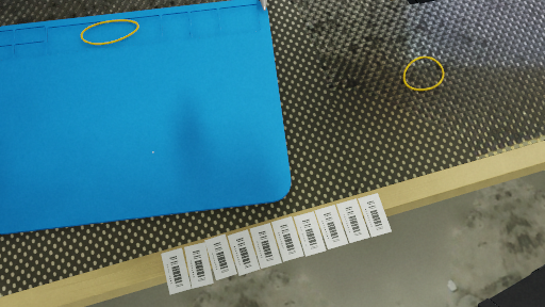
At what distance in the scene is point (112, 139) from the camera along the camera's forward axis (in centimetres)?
56.6

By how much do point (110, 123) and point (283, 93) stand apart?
15.7 cm

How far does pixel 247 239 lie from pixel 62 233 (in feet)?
0.508

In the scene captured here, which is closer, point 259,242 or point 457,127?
point 259,242

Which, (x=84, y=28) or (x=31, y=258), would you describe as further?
(x=84, y=28)

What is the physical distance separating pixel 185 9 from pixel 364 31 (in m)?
0.172

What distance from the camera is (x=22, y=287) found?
520 mm

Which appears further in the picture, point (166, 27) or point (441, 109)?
point (166, 27)

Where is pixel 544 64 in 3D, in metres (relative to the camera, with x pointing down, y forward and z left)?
(-0.081, 0.590, -0.249)

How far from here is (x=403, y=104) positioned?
1.893 feet

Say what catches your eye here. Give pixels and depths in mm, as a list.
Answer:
- blue work mat (82, 119): 574 mm

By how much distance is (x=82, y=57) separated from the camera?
0.601 metres

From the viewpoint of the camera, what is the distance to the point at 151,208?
1.770 ft

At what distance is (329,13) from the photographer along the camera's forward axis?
618mm

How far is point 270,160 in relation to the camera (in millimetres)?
554

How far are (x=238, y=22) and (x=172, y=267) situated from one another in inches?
9.42

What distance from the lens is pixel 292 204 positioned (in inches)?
21.35

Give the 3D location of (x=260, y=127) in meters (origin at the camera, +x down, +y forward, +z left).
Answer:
(-0.023, 0.567, 0.011)
